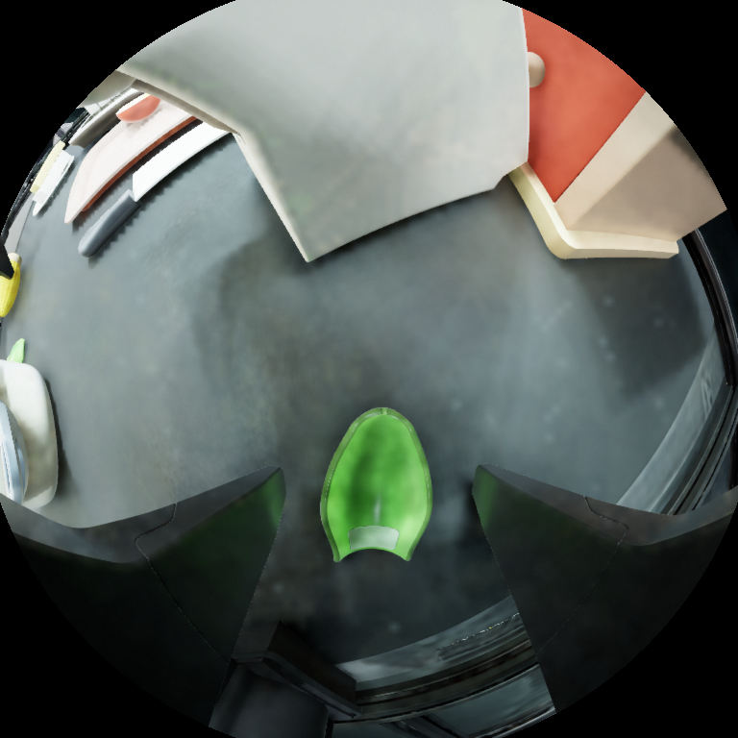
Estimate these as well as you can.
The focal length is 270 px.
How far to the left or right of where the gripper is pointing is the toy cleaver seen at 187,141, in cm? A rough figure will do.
left 12 centimeters

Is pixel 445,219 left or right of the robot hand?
right

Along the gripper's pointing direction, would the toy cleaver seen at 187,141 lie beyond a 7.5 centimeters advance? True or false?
false

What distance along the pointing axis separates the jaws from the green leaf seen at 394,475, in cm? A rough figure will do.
1 centimeter

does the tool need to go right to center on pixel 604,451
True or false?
true

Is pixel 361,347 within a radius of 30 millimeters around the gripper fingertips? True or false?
false

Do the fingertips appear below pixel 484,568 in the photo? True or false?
false

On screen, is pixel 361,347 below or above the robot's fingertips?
above

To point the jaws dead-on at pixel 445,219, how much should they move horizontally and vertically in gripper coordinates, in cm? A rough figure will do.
right 3 centimeters; up 9 centimeters

